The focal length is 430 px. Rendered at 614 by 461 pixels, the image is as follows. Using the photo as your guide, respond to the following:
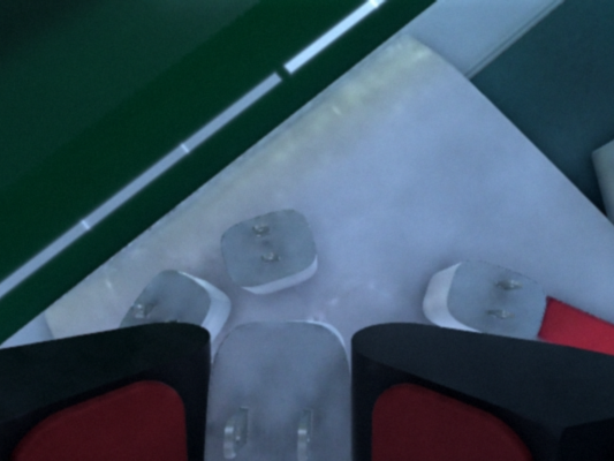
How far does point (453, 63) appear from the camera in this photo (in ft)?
0.895

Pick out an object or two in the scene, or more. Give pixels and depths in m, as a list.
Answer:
- white power adapter [283, 256]: 0.191 m

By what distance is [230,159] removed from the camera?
0.276 m

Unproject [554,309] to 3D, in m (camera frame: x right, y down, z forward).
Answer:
(0.128, 0.041, 0.222)

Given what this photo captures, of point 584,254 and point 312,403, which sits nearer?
point 312,403

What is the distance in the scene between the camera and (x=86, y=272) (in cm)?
26.4

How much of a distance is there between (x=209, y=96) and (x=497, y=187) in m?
0.188

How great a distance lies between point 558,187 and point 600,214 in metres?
0.027

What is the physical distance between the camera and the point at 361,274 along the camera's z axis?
0.770 ft

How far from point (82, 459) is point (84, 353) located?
0.023 m

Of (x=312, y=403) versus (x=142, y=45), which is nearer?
(x=312, y=403)

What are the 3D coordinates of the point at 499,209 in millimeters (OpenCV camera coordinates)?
(108, -12, 240)

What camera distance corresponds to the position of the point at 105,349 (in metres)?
0.091

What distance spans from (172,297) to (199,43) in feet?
0.619

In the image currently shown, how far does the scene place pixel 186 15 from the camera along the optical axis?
0.299 m

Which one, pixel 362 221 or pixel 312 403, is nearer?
pixel 312 403

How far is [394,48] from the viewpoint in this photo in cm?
27.3

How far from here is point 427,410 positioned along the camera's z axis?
7.3 centimetres
